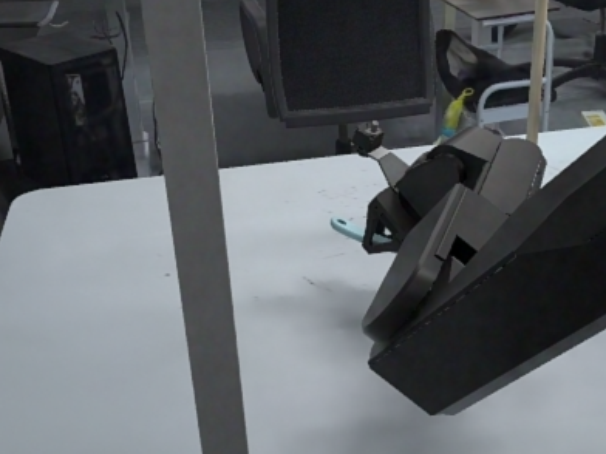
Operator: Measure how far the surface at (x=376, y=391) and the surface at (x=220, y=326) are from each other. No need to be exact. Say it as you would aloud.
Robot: Thirty-nine centimetres
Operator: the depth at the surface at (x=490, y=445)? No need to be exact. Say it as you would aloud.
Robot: Eighty-two centimetres
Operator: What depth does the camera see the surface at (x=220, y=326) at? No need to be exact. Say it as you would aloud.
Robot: Fifty-five centimetres
